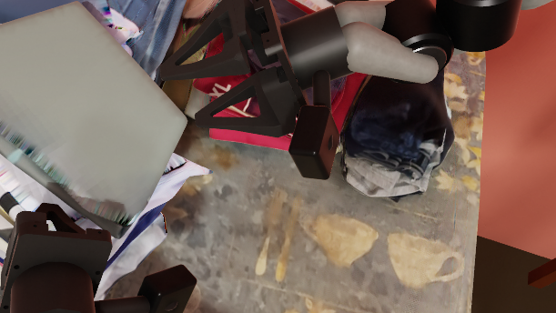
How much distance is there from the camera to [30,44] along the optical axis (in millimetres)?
543

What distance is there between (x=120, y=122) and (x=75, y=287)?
0.178 m

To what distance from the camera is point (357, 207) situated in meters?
0.823

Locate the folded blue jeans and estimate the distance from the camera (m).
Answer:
[144, 41], 0.661 m

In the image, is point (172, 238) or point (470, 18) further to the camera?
point (172, 238)

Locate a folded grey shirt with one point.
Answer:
(62, 124)

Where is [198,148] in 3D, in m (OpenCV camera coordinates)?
(-0.112, -0.011, 0.823)

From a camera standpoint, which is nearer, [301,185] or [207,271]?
[207,271]

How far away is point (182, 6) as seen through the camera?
2.444 ft

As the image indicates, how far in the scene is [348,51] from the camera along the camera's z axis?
1.477 feet

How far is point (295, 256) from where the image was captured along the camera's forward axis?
0.772 m

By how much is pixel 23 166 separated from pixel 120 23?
0.693 ft

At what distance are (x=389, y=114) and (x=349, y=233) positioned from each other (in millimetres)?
171

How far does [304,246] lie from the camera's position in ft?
2.563

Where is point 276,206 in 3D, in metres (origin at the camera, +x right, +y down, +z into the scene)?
(-0.003, 0.068, 0.802)

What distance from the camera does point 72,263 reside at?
1.377 feet

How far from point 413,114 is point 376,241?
0.180 meters

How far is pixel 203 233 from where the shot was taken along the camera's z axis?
76.4 cm

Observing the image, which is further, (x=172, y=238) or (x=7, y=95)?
(x=172, y=238)
